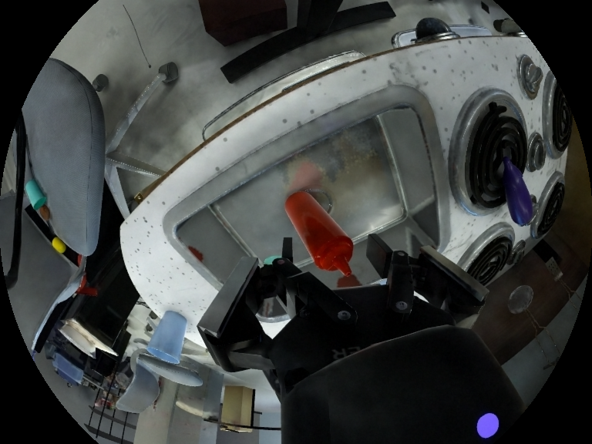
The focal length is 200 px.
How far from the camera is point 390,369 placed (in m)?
0.032

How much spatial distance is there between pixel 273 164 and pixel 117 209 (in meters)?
0.980

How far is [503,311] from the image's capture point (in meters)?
0.195

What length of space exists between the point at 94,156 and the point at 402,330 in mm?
444

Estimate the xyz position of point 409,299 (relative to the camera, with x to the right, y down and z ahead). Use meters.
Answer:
(0.049, 0.033, 0.074)

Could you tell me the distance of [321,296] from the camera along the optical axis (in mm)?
82

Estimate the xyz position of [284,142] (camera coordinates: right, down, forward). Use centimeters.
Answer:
(-0.7, -5.2, 12.8)

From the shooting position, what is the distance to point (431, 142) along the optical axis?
125 mm

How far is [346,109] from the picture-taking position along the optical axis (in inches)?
4.59

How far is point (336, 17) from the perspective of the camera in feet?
1.234

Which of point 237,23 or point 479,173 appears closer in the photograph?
point 479,173

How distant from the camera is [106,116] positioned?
51.8 centimetres

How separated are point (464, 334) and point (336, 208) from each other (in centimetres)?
20.6

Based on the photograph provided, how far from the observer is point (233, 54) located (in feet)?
1.576

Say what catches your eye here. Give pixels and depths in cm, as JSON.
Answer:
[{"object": "purple eggplant", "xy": [516, 191], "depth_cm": 10.6}, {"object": "oven knob", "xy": [423, 29], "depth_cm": 11.3}, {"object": "red squeeze bottle", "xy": [328, 256], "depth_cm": 14.8}, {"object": "hanging round utensil", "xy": [516, 293], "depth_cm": 16.1}, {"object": "blue cup", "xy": [164, 343], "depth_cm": 18.8}]

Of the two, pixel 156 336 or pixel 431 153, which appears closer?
pixel 431 153

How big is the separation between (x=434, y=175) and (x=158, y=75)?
0.713m
